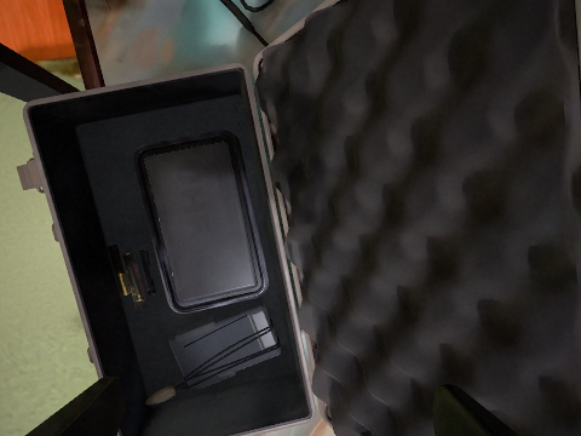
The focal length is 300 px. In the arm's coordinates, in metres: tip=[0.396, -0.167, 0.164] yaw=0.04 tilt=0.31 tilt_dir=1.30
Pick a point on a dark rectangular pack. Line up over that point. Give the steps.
Dark rectangular pack: at (197, 344)
Going straight down, the gripper lands at: (254, 258)
Offset right in the picture ≈ -0.049 m
Offset up in the picture ≈ -0.076 m
Picture right, in the arm's axes = (cos(yaw), sin(yaw)) = (cos(0.04), sin(0.04)) = (0.999, 0.040)
Picture up, in the arm's axes = (-sin(yaw), cos(yaw)) = (-0.040, 0.999)
Move = offset right · picture right + offset up · picture up = -0.049 · (0.999, 0.040) + (-0.076) · (-0.040, 0.999) = (-0.046, -0.078) m
Goal = tip + move = (0.396, -0.167) + (-0.046, -0.078) = (0.350, -0.245) m
Length of the move = √((-0.046)² + (-0.078)²) = 0.091 m
Lined up before moving (within 0.02 m)? 0.091 ≥ 0.02, so no
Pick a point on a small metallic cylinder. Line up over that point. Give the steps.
Small metallic cylinder: at (133, 273)
Going straight down, the gripper lands at: (254, 258)
Offset right in the picture ≈ -0.104 m
Offset up in the picture ≈ -0.014 m
Picture right, in the arm's axes = (cos(yaw), sin(yaw)) = (cos(0.04), sin(0.04)) = (0.999, 0.040)
Picture up, in the arm's axes = (-sin(yaw), cos(yaw)) = (-0.040, 0.999)
Move = offset right · picture right + offset up · picture up = -0.104 · (0.999, 0.040) + (-0.014) · (-0.040, 0.999) = (-0.103, -0.018) m
Goal = tip + move = (0.396, -0.167) + (-0.103, -0.018) = (0.293, -0.185) m
Length of the move = √((-0.103)² + (-0.018)²) = 0.105 m
Lined up before moving (within 0.02 m)? 0.105 ≥ 0.02, so no
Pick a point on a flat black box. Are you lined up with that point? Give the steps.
Flat black box: at (187, 214)
Going straight down, the gripper lands at: (254, 258)
Offset right in the picture ≈ -0.056 m
Offset up in the picture ≈ 0.037 m
Picture right, in the arm's axes = (cos(yaw), sin(yaw)) = (cos(0.04), sin(0.04)) = (0.999, 0.040)
Picture up, in the arm's axes = (-sin(yaw), cos(yaw)) = (-0.040, 0.999)
Move = offset right · picture right + offset up · picture up = -0.056 · (0.999, 0.040) + 0.037 · (-0.040, 0.999) = (-0.057, 0.035) m
Goal = tip + move = (0.396, -0.167) + (-0.057, 0.035) = (0.339, -0.132) m
Length of the move = √((-0.057)² + 0.035²) = 0.067 m
Lined up (within 0.02 m)? 0.067 ≥ 0.02, so no
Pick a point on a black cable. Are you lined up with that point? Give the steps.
Black cable: at (240, 12)
Going straight down, the gripper lands at: (254, 258)
Offset right in the picture ≈ -0.014 m
Offset up in the picture ≈ 0.208 m
Picture right, in the arm's axes = (cos(yaw), sin(yaw)) = (cos(0.04), sin(0.04)) = (0.999, 0.040)
Picture up, in the arm's axes = (-sin(yaw), cos(yaw)) = (-0.040, 0.999)
Move = offset right · picture right + offset up · picture up = -0.014 · (0.999, 0.040) + 0.208 · (-0.040, 0.999) = (-0.022, 0.207) m
Goal = tip + move = (0.396, -0.167) + (-0.022, 0.207) = (0.374, 0.040) m
Length of the move = √((-0.022)² + 0.207²) = 0.208 m
Lined up (within 0.02 m)? 0.208 ≥ 0.02, so no
